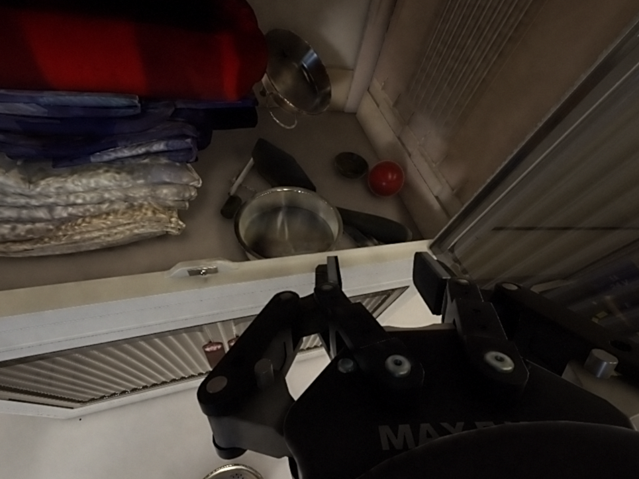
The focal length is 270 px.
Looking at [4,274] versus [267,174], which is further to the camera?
[267,174]

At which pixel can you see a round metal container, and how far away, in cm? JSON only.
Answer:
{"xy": [287, 75], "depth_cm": 31.1}

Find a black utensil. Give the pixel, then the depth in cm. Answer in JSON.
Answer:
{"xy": [283, 171], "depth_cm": 28.3}

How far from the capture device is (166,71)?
0.512 feet

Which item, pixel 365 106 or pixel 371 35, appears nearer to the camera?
pixel 371 35

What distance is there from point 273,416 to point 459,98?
0.287m

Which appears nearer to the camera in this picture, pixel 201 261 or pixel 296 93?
pixel 201 261

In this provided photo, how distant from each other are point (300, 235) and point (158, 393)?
333 millimetres

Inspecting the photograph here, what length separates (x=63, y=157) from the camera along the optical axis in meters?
0.174

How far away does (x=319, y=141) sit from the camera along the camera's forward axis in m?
0.364

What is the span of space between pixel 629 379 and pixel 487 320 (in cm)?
4.0

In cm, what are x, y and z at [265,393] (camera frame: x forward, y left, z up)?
(7.3, 1.6, -4.6)

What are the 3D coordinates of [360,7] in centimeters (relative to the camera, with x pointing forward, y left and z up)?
(33.6, -4.7, 25.4)

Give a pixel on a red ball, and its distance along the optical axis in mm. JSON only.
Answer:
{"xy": [385, 174], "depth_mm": 292}

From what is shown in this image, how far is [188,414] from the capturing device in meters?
0.367

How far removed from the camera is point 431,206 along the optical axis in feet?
0.930

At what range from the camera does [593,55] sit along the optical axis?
164 millimetres

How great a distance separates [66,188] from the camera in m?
0.169

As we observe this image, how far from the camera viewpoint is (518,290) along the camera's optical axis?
4.18 inches

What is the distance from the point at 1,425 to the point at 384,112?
25.26 inches
